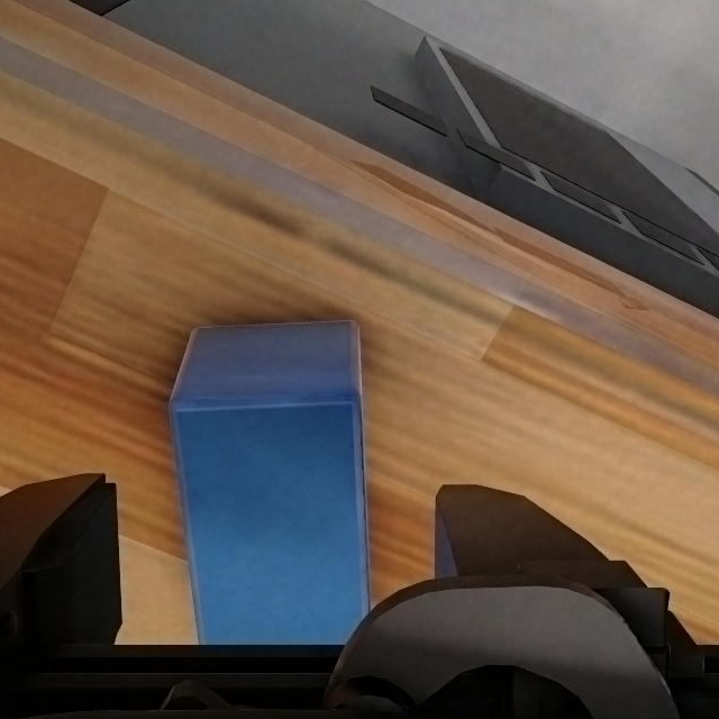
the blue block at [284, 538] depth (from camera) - 16 centimetres.
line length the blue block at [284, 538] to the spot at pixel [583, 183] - 19 centimetres.
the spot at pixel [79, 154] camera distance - 16 centimetres.
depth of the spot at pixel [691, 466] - 19 centimetres.
